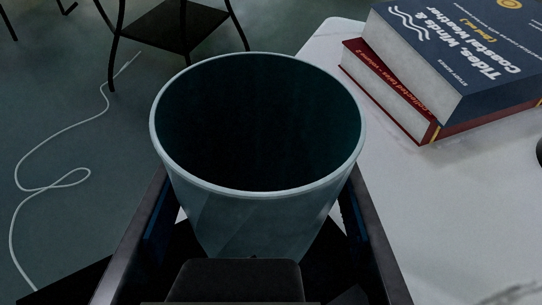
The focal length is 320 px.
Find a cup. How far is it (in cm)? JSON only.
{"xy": [276, 186], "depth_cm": 21.4}
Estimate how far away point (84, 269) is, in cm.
23.3
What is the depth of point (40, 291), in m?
0.22
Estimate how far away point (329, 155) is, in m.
0.16
